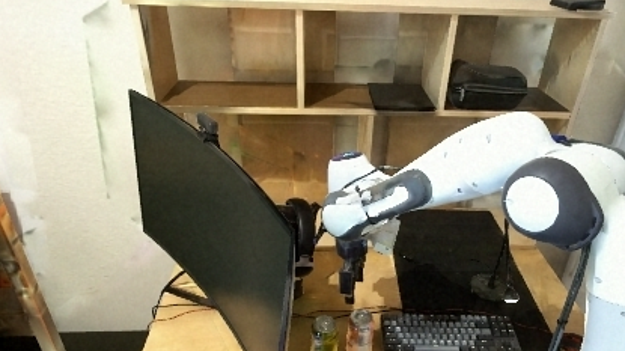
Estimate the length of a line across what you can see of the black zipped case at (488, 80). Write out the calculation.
Physical size ≈ 13.3 cm
Opposite edges: (484, 109), (491, 64)
Size in pixels = √((491 - 484)² + (109 - 64)²) = 46 px
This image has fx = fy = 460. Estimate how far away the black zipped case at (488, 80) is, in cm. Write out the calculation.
Distance from the camera = focal length · physical size / size in pixels = 460 · 13.3 / 46 = 133.0 cm
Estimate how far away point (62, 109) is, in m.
1.507
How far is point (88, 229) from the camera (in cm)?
175.9
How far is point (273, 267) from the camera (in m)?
0.777
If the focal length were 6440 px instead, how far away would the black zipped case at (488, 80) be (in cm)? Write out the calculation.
Distance from the camera = focal length · physical size / size in pixels = 6440 · 13.3 / 46 = 1862.0 cm
